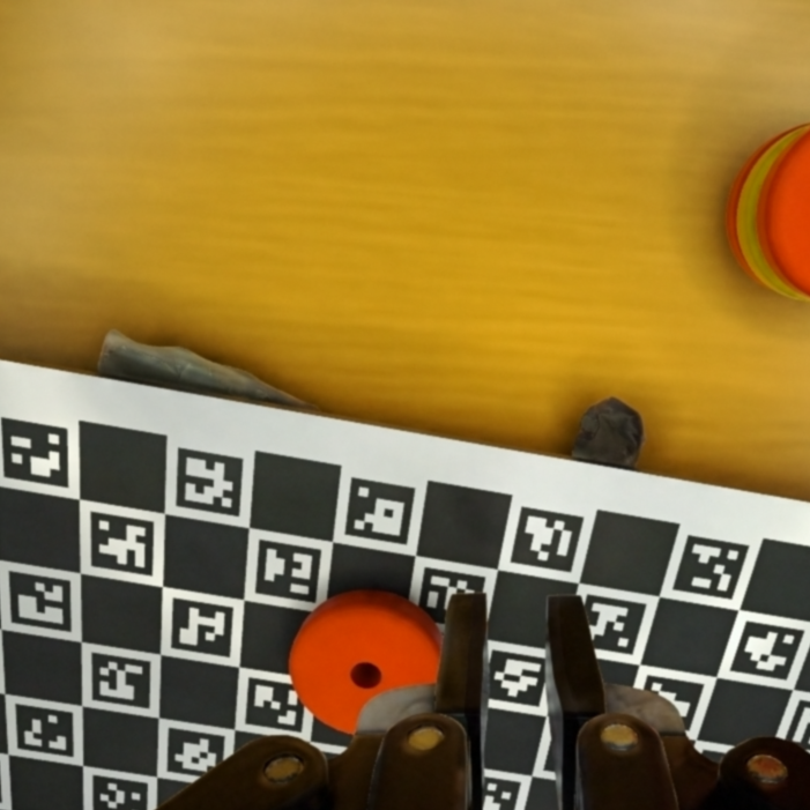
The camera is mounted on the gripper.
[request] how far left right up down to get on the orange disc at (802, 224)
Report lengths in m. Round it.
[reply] right: 0.06, up: 0.08
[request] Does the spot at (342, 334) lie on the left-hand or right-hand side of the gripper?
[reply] left
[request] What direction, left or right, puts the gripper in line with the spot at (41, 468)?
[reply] left
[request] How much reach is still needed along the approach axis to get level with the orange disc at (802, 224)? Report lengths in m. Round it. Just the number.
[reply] 0.03
